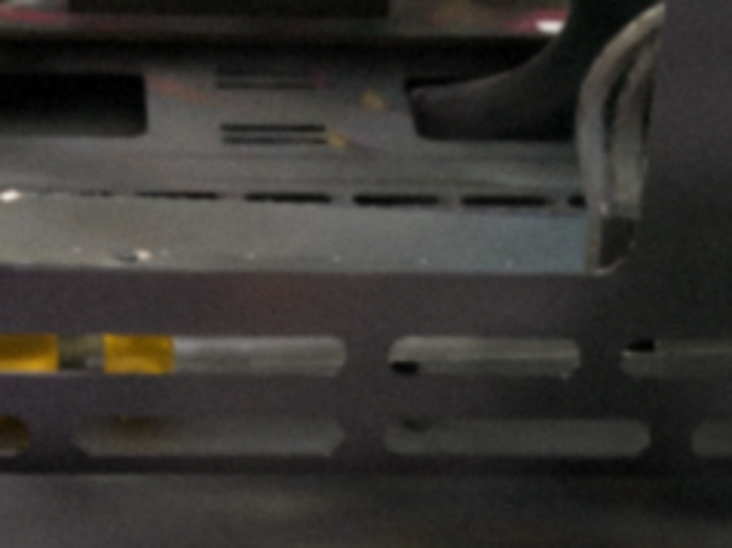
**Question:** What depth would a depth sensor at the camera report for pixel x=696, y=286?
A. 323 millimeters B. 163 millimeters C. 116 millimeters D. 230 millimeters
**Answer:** A. 323 millimeters

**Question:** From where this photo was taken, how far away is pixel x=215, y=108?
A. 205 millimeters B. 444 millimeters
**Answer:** B. 444 millimeters

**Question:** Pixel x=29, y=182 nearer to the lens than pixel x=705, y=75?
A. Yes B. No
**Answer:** B. No

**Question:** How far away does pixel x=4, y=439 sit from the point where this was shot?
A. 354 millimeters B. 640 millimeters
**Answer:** A. 354 millimeters

